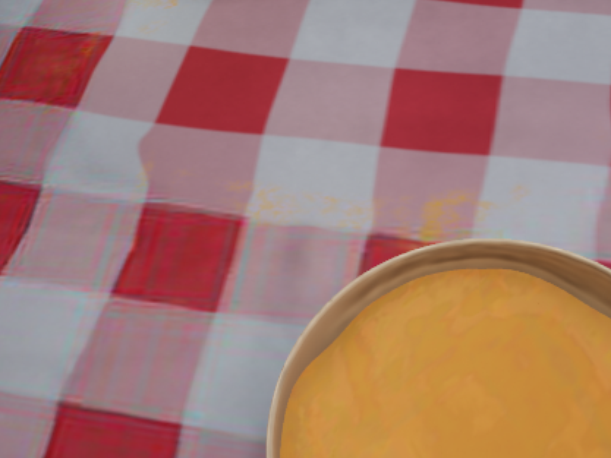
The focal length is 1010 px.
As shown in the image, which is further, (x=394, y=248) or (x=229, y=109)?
(x=229, y=109)

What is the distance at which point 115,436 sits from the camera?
1.098ft

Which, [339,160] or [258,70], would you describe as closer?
[339,160]

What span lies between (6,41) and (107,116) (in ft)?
0.225

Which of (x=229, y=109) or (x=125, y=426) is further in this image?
(x=229, y=109)

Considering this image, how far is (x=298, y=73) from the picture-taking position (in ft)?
1.371

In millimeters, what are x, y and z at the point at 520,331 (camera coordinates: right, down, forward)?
(61, 29, 287)

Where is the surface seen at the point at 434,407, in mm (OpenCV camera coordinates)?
(35, 48, 274)

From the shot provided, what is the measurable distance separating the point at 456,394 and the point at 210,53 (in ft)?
0.694

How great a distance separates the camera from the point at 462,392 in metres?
0.275

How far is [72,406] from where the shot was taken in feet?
1.124

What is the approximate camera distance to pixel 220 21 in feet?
1.443

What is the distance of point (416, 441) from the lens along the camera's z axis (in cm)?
26.8

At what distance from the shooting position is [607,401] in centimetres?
27.2

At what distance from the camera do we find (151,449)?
33.1 centimetres

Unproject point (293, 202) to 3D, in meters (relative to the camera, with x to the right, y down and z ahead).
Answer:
(-0.004, -0.010, 0.381)

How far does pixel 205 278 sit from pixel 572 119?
6.09 inches

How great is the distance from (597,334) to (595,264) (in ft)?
0.067

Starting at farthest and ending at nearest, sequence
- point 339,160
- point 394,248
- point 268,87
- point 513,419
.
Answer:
point 268,87 > point 339,160 > point 394,248 > point 513,419

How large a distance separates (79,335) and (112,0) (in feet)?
0.556

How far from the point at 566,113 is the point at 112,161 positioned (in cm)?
18.0

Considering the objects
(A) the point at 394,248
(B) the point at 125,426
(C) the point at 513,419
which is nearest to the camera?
(C) the point at 513,419

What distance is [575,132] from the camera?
38.7cm
